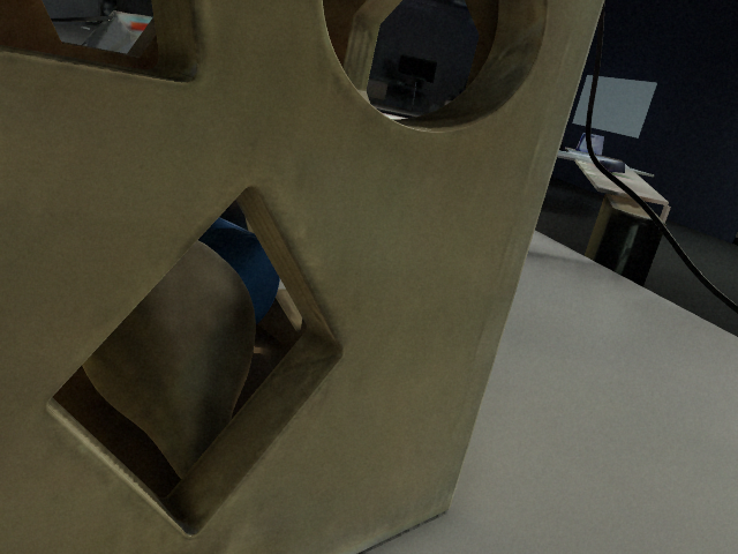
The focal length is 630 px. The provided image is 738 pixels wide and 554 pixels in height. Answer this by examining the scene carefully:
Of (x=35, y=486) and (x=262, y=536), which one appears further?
(x=262, y=536)

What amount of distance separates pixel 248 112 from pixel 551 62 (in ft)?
0.201

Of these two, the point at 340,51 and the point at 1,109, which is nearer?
the point at 1,109

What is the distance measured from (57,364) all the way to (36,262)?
12mm

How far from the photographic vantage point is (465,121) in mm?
103

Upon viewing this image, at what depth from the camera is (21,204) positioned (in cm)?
6.1

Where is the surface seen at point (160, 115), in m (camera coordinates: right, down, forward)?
(-0.022, -0.017, 0.067)

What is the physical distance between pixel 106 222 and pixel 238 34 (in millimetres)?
25

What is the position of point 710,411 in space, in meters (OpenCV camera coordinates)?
(0.131, 0.052, 0.240)

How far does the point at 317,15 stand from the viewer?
7.5 centimetres

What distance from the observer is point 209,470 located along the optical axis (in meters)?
0.100

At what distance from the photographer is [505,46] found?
0.111m

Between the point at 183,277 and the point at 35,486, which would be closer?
the point at 35,486

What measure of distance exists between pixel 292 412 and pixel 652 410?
0.176 m

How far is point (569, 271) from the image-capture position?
0.413 m

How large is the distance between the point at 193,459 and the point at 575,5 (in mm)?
102

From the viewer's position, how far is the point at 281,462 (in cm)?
10.1

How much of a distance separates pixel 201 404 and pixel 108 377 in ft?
0.064

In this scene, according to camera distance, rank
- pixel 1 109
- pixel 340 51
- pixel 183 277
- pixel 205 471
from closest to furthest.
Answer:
pixel 1 109
pixel 205 471
pixel 183 277
pixel 340 51

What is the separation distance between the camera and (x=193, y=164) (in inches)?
2.82

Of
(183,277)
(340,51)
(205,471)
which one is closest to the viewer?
(205,471)

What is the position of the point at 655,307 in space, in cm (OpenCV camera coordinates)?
(17.1, 1.8, 37.3)

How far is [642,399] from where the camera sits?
236 millimetres
